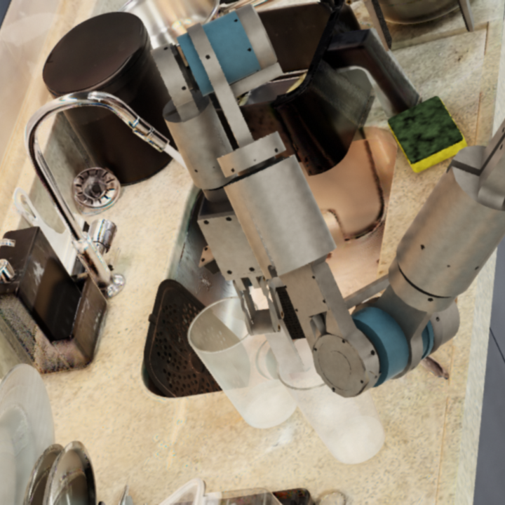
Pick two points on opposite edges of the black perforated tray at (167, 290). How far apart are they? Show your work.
Actual size ≈ 15.0 cm
Opposite edges: (164, 280), (187, 393)
Size in pixels = √((187 − 164)² + (393 − 280)²) = 115 px
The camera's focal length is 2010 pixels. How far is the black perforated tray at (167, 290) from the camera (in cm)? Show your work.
Depth = focal length × actual size ÷ size in pixels = 2010 × 15.0 ÷ 115 = 262.2 cm
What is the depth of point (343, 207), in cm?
266.0
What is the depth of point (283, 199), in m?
1.80
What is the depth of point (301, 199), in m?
1.81
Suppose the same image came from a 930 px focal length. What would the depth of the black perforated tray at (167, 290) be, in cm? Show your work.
Depth = focal length × actual size ÷ size in pixels = 930 × 15.0 ÷ 115 = 121.3 cm
